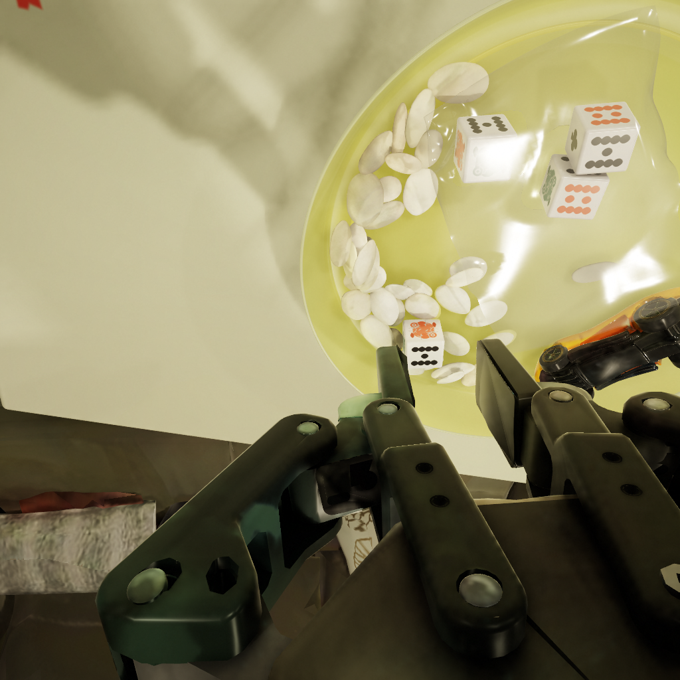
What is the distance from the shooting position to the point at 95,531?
158.9 centimetres

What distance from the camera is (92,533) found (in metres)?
1.586

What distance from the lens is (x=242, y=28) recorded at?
0.539ft

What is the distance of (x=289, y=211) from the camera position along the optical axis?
205 mm

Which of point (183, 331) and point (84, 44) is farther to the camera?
point (183, 331)

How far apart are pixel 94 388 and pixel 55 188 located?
106 millimetres

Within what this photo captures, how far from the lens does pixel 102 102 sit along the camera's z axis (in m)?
0.178

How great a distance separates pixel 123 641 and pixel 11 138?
176mm

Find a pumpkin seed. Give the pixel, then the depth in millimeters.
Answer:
(376,148), 182 millimeters

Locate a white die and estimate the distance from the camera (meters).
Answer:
(420, 348), 0.226 meters

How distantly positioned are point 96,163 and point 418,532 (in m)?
0.173

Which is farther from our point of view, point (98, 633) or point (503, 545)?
point (98, 633)

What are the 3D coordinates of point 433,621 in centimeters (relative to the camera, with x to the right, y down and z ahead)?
(1.2, 3.8, 7.3)

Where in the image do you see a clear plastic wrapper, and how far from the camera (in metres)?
(554, 165), 0.171 metres

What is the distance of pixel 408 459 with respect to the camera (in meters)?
0.097

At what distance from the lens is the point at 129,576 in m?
0.081

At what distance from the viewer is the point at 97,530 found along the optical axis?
1.591 m

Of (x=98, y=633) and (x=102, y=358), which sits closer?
(x=102, y=358)

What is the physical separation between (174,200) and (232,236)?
2.5cm

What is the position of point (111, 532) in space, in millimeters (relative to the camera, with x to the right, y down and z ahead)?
(-669, 564, 1597)
